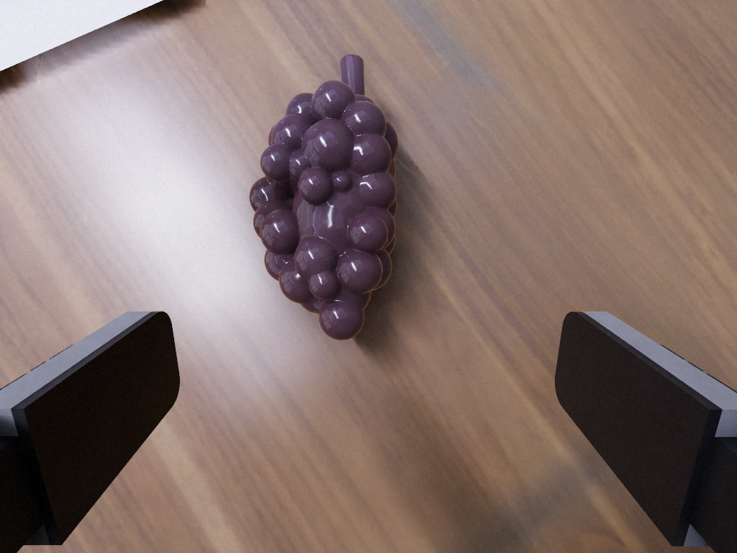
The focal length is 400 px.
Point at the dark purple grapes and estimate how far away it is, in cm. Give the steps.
Location: (338, 242)
Opposite edges: (320, 326), (325, 81)
Size in the image = sqrt((325 - 320)^2 + (326 - 81)^2) = 245 px
True size ≈ 10.9 cm
Distance = focal length * true size / size in the image = 400 * 10.9 / 245 = 17.8 cm
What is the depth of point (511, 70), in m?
0.240
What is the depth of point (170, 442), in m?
0.210
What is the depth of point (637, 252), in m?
0.226
